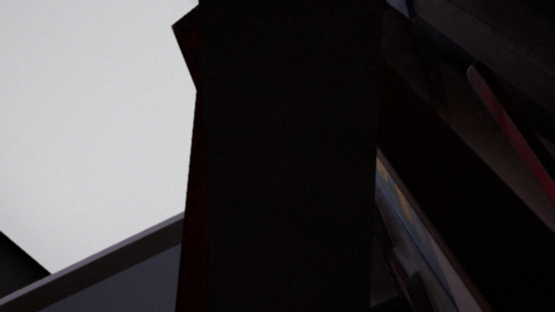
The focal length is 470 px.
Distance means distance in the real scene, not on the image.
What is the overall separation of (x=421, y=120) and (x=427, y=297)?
180.2cm

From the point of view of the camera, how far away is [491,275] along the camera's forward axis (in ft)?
0.643

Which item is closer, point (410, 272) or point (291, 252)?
point (291, 252)

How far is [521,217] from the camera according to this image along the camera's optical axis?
209mm

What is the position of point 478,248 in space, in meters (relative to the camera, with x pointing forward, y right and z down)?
(0.207, 0.089, 0.041)

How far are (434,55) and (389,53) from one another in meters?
0.066

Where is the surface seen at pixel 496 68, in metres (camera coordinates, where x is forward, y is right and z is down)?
(0.351, 0.164, -0.066)

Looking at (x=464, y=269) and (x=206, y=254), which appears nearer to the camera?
(x=464, y=269)

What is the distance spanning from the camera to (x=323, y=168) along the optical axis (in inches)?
1.03

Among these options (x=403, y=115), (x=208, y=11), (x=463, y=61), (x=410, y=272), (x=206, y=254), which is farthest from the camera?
(x=410, y=272)

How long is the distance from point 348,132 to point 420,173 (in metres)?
0.236

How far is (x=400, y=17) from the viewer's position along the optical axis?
0.641 metres

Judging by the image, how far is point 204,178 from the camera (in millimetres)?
304

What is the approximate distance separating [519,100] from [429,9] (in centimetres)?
11.6

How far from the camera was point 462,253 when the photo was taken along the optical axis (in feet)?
0.682

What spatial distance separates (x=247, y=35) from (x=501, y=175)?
56.1 cm

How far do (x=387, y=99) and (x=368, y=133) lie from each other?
0.290 metres

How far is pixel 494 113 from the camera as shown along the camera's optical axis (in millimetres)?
383

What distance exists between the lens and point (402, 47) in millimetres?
631

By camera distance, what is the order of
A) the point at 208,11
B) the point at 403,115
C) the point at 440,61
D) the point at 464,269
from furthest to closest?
the point at 440,61 → the point at 403,115 → the point at 464,269 → the point at 208,11

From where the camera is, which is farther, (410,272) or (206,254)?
(410,272)

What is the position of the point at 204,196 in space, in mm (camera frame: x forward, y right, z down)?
(290, -45, 25)

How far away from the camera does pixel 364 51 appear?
25mm
